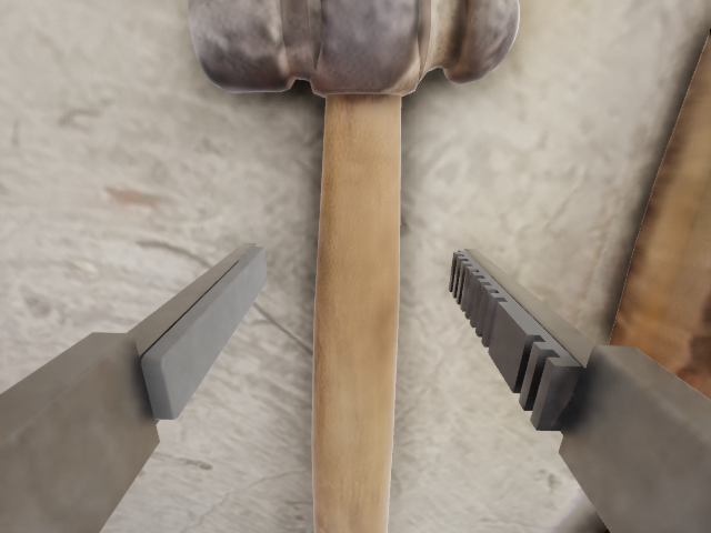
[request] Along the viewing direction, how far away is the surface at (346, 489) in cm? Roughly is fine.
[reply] 13 cm.
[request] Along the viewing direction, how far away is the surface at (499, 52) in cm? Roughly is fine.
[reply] 8 cm.
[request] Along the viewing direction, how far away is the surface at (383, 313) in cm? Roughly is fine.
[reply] 10 cm.
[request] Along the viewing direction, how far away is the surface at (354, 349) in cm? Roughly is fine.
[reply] 11 cm.
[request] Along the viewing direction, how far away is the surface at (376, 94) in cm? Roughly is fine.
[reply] 8 cm.
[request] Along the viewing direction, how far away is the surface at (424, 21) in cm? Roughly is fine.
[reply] 7 cm.
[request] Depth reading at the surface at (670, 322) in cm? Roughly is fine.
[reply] 10 cm.
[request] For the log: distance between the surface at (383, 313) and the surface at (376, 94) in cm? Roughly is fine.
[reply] 6 cm.
